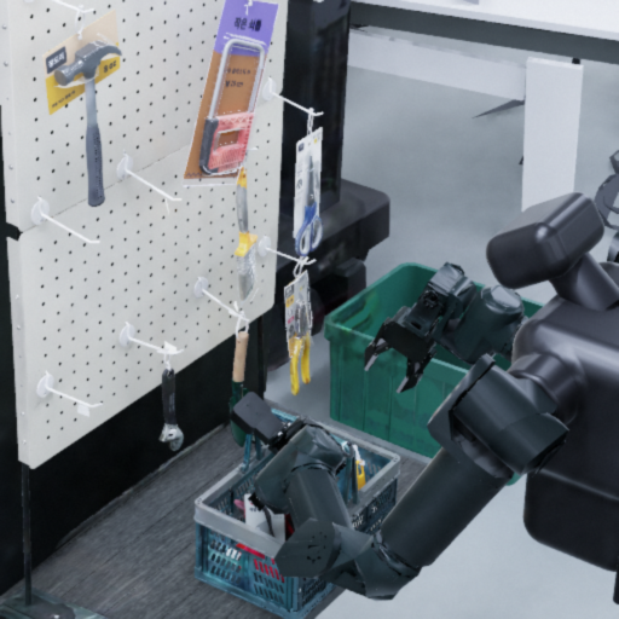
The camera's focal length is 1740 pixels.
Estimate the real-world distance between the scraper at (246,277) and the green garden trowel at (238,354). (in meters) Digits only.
0.15
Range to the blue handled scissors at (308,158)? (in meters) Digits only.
2.74
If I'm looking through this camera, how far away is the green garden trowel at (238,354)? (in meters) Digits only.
2.76
